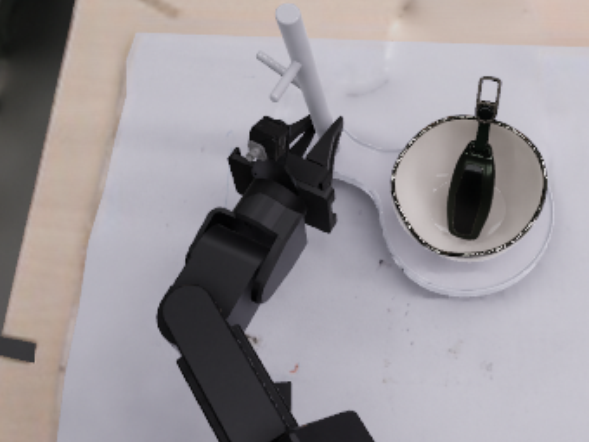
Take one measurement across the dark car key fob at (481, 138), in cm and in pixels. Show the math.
Physical size ~ 15.6 cm
Edges: (461, 239), (494, 76)
Apparent size = sqrt((494 - 461)**2 + (239 - 76)**2) = 166 px
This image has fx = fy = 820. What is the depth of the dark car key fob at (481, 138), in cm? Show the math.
Distance = focal length * physical size / apparent size = 820 * 15.6 / 166 = 77.1 cm
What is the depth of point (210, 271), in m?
0.677
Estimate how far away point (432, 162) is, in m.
0.793
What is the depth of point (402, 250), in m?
0.791
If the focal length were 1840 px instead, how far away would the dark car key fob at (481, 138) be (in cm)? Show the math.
Distance = focal length * physical size / apparent size = 1840 * 15.6 / 166 = 172.9 cm
